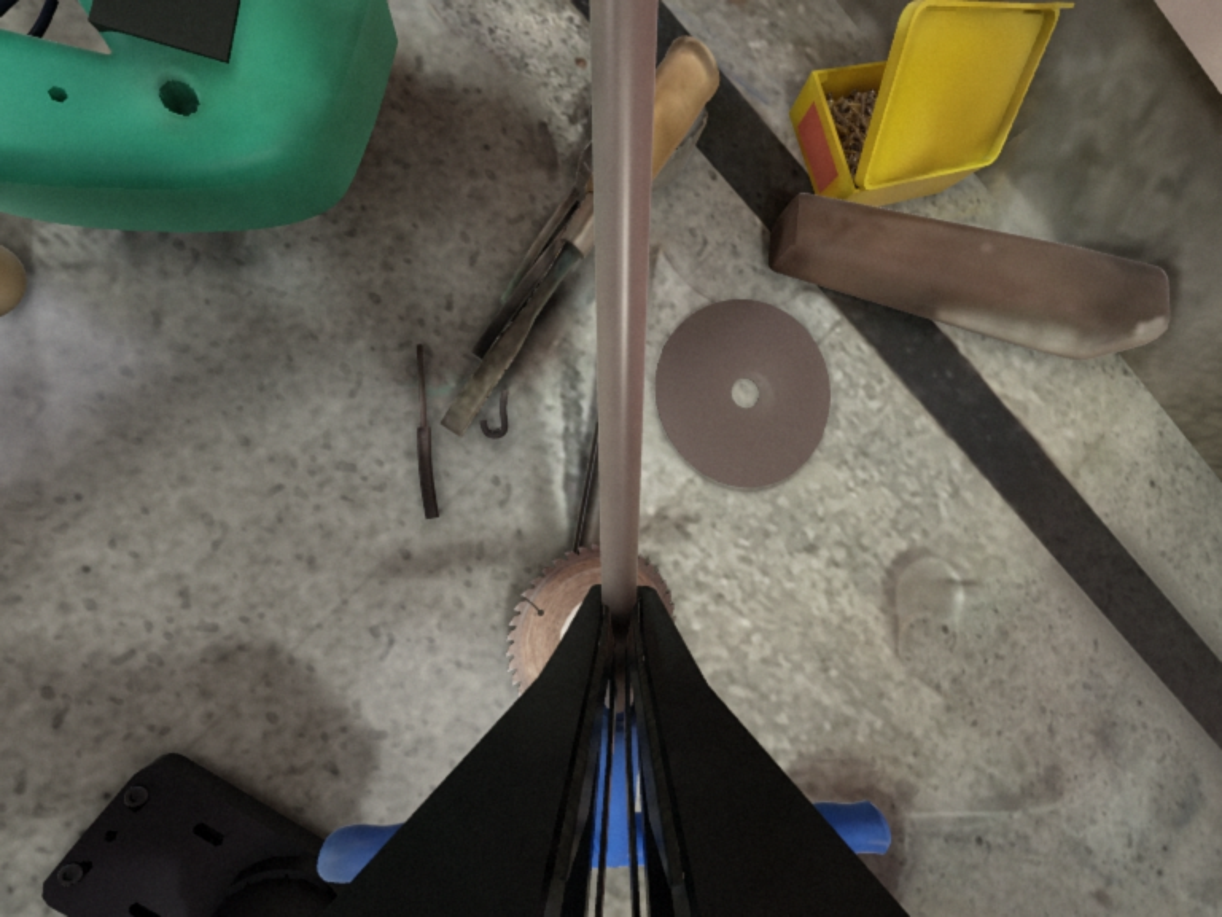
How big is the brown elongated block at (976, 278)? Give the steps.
Real size ≈ 26.9 cm
Opposite edges: (773, 227), (1167, 326)
Apparent size = √((1167 - 773)² + (326 - 227)²) = 406 px
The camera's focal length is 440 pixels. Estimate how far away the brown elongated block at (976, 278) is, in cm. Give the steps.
Depth = focal length · real size / apparent size = 440 · 26.9 / 406 = 29.2 cm
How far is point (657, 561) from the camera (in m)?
0.273
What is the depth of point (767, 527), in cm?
28.9
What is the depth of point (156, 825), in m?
0.208
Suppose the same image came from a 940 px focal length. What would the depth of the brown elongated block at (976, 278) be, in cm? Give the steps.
Depth = focal length · real size / apparent size = 940 · 26.9 / 406 = 62.3 cm
